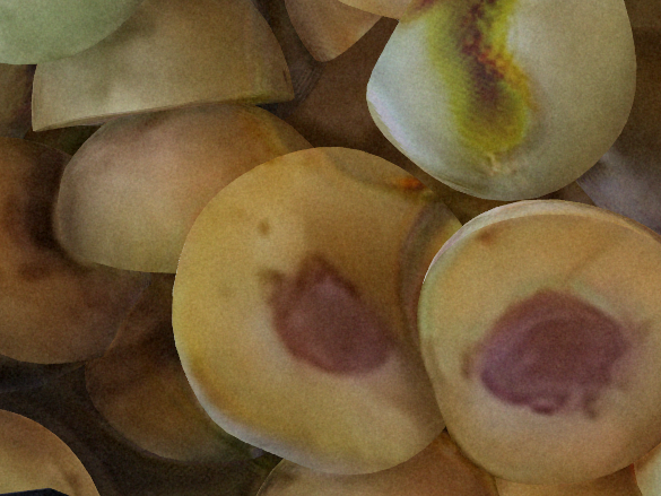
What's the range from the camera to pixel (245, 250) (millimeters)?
637 mm
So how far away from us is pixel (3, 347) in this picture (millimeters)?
673 mm
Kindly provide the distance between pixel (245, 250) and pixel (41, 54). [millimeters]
71 mm
